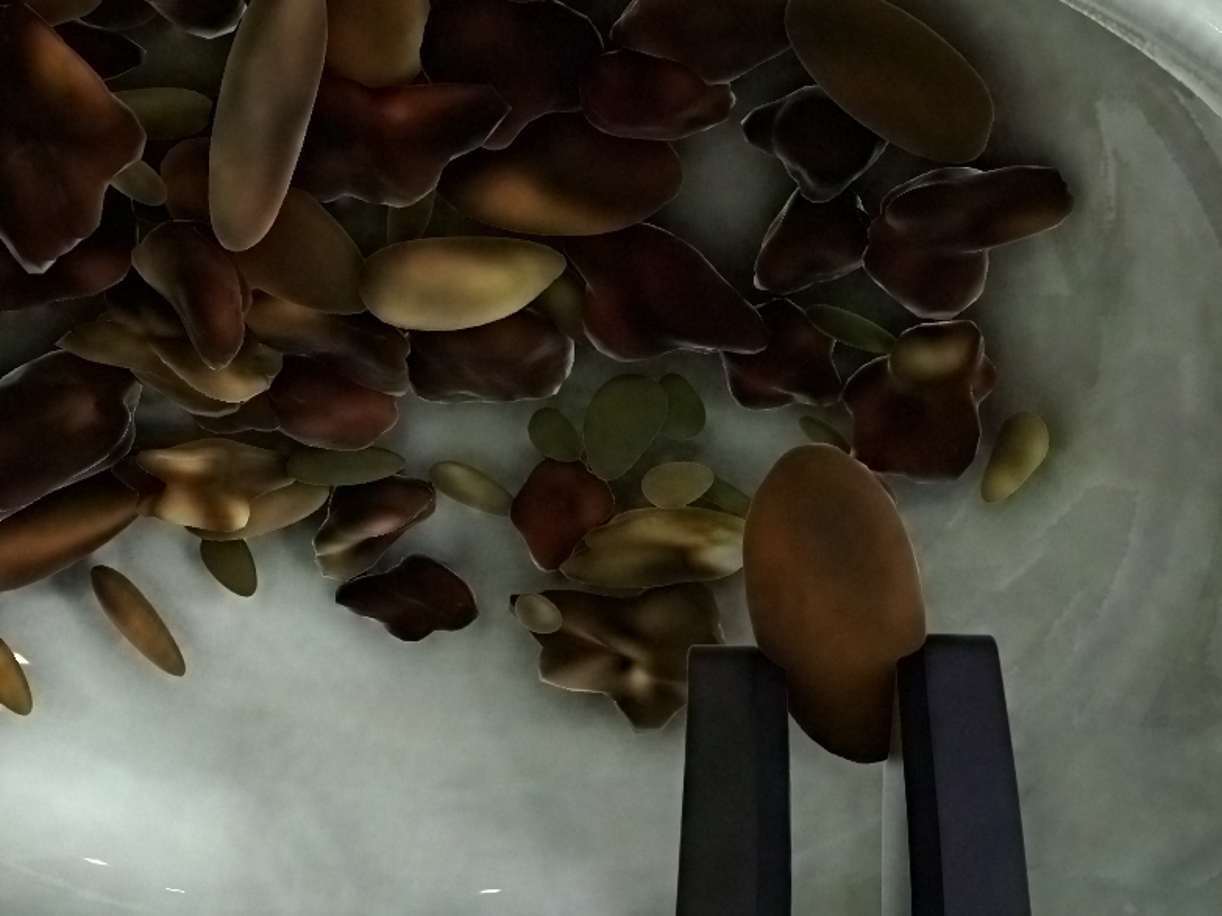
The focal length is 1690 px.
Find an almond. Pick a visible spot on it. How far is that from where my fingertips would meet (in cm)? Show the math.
Where the fingertips would meet: at (839, 733), depth ≈ 12.2 cm
Almond: at (821, 629), depth ≈ 10.9 cm
Forward = object depth − fingertip depth = 10.9 − 12.2 = -1.3 cm
Right of the fingertips ≈ -0.1 cm
Down from the fingertips ≈ -0.9 cm
Total distance = √(forward² + right² + down²) = √((-1.3)² + (-0.1)² + (-0.9)²) = 1.6 cm
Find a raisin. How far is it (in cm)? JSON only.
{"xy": [514, 49], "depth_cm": 13.5}
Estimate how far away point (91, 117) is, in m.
0.118
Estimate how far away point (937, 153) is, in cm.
13.8
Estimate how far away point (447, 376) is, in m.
0.164
